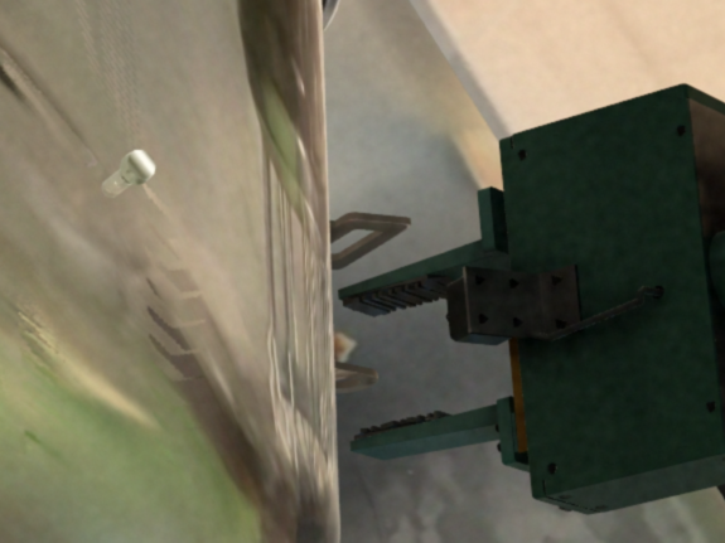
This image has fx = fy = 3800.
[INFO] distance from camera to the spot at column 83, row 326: 1.34 m
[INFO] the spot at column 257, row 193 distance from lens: 1.41 m
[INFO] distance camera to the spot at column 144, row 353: 1.35 m
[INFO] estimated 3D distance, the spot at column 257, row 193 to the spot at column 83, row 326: 0.10 m
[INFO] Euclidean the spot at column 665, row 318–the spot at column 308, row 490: 0.16 m
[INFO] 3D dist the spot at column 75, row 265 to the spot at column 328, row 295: 0.15 m
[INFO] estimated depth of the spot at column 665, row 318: 1.47 m
